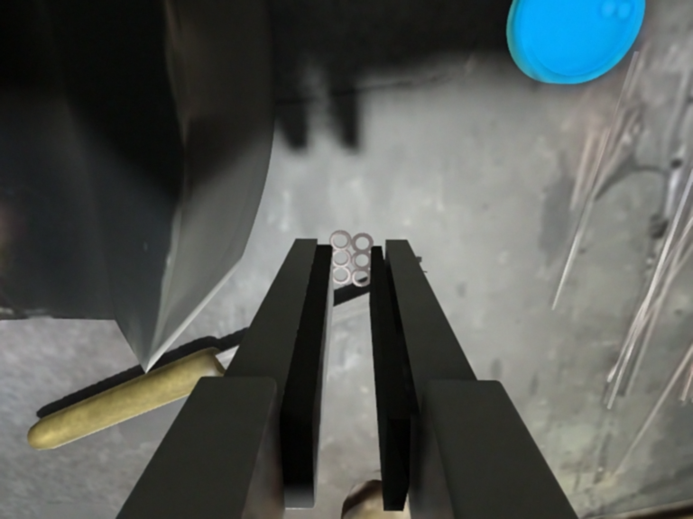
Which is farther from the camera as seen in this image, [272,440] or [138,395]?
[138,395]

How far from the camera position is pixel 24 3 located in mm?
98

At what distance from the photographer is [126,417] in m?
0.156

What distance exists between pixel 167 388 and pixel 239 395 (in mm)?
130

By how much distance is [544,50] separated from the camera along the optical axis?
11.3cm

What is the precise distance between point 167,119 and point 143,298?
41 millimetres

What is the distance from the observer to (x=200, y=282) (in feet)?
0.350

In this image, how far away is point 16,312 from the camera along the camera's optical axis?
0.134m

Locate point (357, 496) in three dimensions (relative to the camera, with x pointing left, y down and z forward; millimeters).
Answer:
(-4, 93, 170)

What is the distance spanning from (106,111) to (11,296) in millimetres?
77

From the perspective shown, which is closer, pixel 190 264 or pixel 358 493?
pixel 190 264

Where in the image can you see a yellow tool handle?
[108,414]

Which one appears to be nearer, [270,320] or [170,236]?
[270,320]

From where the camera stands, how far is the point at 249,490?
28mm

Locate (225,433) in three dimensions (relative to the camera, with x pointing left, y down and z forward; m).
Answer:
(0.009, 0.013, 0.032)

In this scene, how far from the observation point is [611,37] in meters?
0.112

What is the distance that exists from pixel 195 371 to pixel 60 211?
0.064m

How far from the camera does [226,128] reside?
0.306ft
